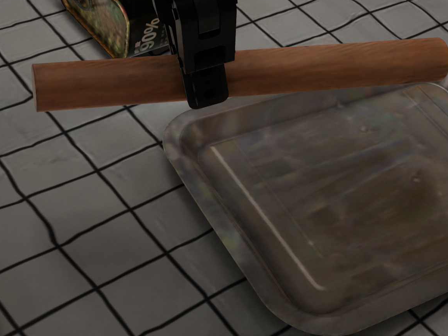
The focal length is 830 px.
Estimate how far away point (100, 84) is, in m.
0.422
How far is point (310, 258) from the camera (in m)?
0.479
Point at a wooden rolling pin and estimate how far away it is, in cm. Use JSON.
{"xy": [241, 73], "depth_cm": 44.4}
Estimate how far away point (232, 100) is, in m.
0.548
